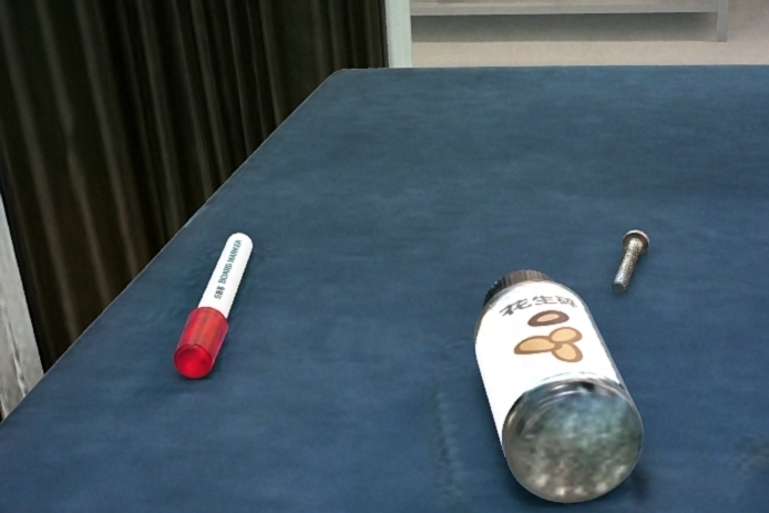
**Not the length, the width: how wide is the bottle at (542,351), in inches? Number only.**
2.2

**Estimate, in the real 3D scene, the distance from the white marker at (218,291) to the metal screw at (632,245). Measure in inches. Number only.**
9.0

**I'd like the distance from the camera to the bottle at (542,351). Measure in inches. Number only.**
20.0

